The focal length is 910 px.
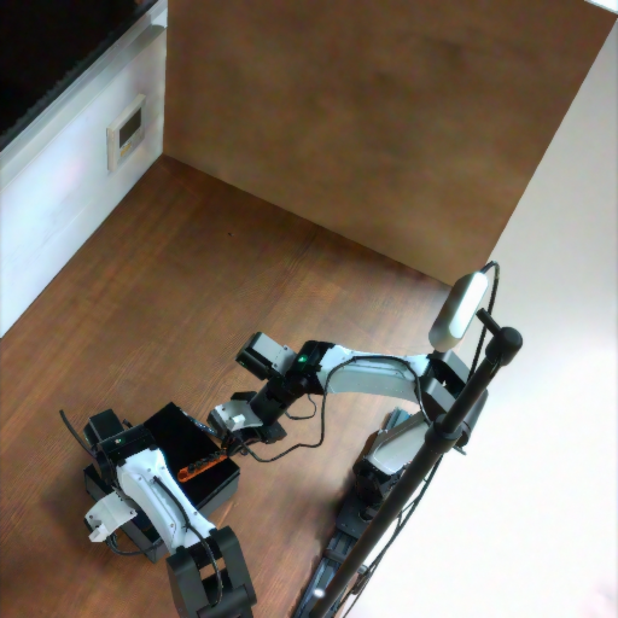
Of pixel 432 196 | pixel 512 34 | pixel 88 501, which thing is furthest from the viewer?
pixel 432 196

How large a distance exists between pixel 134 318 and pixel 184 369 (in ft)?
0.511

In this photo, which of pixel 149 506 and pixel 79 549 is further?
pixel 79 549

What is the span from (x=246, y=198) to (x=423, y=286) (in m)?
0.447

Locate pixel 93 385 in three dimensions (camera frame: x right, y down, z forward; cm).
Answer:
(-41.2, 14.6, 174.1)

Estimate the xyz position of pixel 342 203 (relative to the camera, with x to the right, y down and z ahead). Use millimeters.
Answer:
(72, -230, 1985)

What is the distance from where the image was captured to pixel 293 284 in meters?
1.960

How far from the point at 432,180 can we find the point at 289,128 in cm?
31.7

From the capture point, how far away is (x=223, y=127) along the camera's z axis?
1965mm

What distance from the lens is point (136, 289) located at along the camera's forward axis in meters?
1.885

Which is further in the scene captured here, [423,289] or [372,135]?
[423,289]

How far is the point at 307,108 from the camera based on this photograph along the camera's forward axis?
1821mm

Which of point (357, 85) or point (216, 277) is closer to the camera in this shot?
point (357, 85)

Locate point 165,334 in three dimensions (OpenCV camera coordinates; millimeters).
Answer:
(-288, 52, 1833)

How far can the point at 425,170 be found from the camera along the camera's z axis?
181.1 cm

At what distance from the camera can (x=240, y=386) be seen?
5.884ft

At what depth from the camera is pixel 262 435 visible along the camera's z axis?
4.984ft

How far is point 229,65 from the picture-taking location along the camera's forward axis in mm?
1824

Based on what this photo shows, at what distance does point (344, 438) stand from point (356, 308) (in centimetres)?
31.5

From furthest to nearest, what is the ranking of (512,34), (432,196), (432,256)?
(432,256)
(432,196)
(512,34)

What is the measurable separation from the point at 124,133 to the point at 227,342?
467 mm

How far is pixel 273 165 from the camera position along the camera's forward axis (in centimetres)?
198.9

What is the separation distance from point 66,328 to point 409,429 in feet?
2.458
